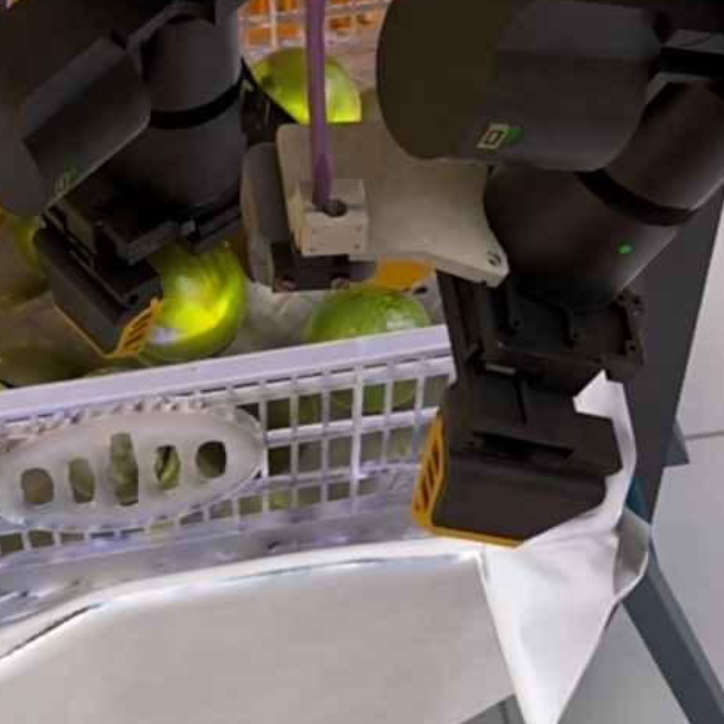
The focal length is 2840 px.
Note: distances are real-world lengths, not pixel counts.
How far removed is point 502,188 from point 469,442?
0.082m

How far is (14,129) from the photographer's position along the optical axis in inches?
41.21

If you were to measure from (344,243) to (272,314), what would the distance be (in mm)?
491

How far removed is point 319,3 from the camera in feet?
2.781

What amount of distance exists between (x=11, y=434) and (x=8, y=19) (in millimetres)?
204

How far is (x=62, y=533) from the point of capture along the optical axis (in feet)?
4.208

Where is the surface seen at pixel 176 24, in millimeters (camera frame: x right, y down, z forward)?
(-70, -128, 1085)

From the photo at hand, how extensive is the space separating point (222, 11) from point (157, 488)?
26.1 centimetres

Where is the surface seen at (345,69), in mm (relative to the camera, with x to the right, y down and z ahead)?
(-8, -142, 1387)

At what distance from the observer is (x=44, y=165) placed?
1055 mm

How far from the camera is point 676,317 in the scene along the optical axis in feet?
6.012

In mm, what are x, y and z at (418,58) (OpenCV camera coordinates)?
(16, -87, 823)

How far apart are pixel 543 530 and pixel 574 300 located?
0.265 feet

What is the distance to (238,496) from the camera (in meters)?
1.259

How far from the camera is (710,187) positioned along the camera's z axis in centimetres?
87.5

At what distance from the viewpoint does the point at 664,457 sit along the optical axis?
196.9cm

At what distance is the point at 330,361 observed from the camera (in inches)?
46.55

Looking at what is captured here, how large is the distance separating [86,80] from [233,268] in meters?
0.198
